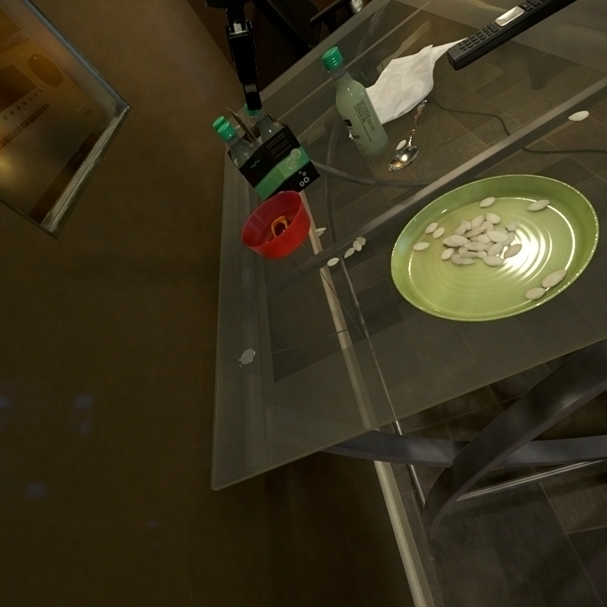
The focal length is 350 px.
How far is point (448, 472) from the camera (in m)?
0.597
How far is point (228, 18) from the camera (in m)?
0.454
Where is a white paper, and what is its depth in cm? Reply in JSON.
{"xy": [398, 80], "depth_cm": 66.5}
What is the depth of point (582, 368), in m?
0.380
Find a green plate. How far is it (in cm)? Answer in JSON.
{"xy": [506, 289], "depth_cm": 32.9}
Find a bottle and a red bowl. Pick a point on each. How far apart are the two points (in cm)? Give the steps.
Bottle: at (265, 125), depth ≈ 58.2 cm
Red bowl: at (287, 200), depth ≈ 59.8 cm
Difference across the image ≈ 12.6 cm
Depth difference = 59.8 − 58.2 = 1.6 cm
Total distance = √(difference across the image² + depth difference²) = √(12.6² + 1.6²) = 12.7 cm
